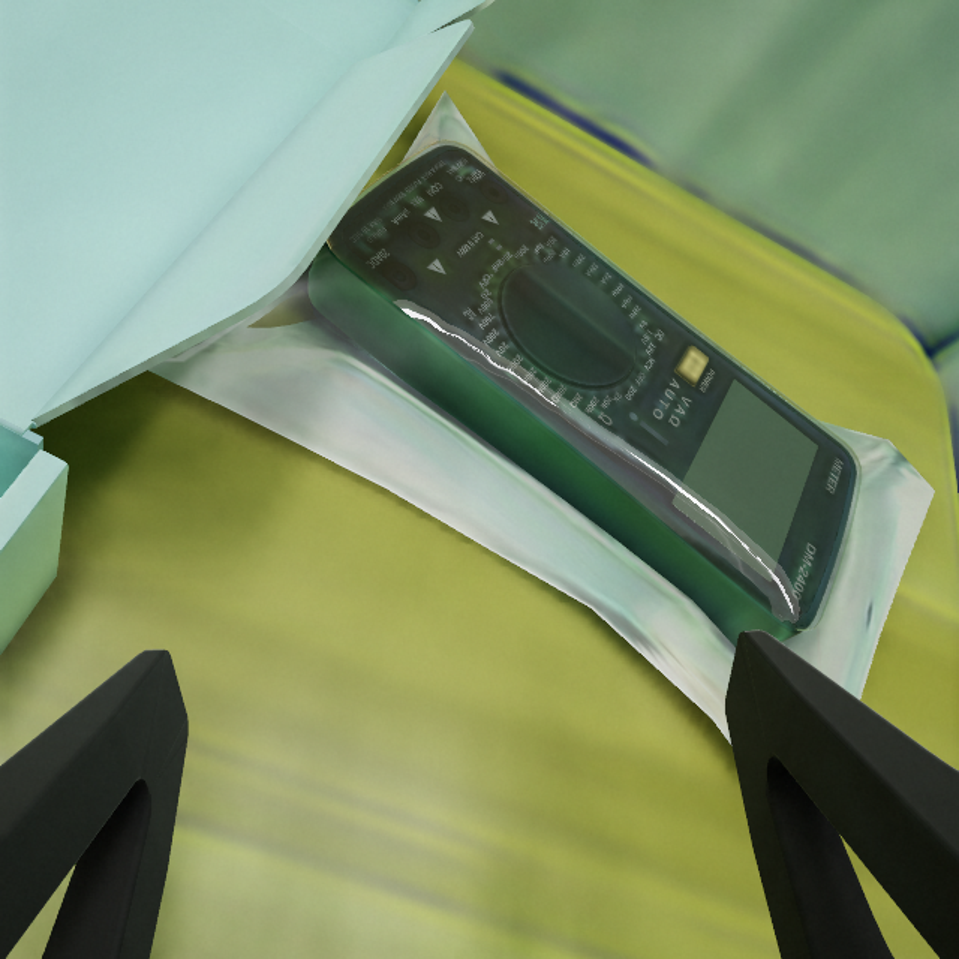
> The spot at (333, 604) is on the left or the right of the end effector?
left
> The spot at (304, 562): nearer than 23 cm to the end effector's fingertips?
yes
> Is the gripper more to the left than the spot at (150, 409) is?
no
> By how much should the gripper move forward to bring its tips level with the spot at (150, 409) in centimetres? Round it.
11
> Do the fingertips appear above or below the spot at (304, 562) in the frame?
below
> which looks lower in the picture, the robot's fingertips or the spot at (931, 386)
the robot's fingertips
